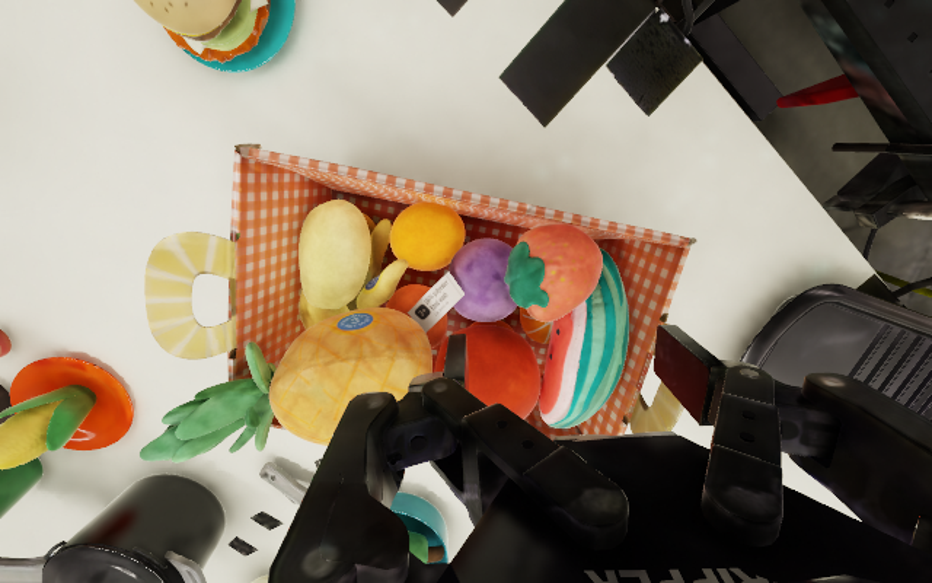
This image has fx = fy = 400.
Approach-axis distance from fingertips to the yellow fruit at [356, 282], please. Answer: Something like 104 millimetres.
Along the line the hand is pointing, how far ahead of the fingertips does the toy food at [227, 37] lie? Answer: It's 130 millimetres.
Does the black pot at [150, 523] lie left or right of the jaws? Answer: The black pot at [150, 523]? left.
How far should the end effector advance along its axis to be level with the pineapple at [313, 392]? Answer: Something like 33 millimetres.
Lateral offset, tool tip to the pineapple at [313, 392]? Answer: Best guess: 124 millimetres to the left.
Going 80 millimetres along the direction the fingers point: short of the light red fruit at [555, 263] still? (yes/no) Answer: no
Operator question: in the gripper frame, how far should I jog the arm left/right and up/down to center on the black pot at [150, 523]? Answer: To line the gripper up with the black pot at [150, 523] in its own frame, it should move 320 millimetres to the left and 230 millimetres down.
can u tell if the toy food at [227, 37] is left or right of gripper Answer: Going by the photo, left.
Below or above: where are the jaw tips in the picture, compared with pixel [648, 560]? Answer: In the picture, the jaw tips are above pixel [648, 560].
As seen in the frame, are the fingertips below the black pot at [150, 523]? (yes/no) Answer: No.
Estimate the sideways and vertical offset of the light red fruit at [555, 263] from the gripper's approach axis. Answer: The gripper should go 7 millimetres to the right and 24 millimetres up.
